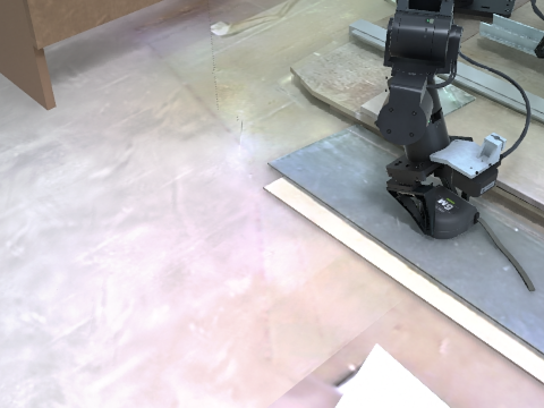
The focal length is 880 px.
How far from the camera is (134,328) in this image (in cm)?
105.0

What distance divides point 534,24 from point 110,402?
0.959 m

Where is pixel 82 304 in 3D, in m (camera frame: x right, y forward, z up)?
(-0.235, 1.081, -0.124)

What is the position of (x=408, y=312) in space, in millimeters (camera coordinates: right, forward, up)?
(165, 1059, -131)

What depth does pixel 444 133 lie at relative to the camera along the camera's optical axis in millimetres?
1091

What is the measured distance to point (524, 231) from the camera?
1157mm

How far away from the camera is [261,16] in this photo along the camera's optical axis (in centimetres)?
162.7

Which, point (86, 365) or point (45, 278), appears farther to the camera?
point (45, 278)

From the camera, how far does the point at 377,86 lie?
4.499ft

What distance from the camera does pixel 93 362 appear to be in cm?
101.1

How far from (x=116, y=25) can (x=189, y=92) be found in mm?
277

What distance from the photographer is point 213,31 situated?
1.590m

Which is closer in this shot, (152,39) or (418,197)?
(418,197)

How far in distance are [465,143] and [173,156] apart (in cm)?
44.4

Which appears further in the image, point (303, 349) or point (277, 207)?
point (277, 207)

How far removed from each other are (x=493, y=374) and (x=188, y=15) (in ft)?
3.088

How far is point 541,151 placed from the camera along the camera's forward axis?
3.988 ft
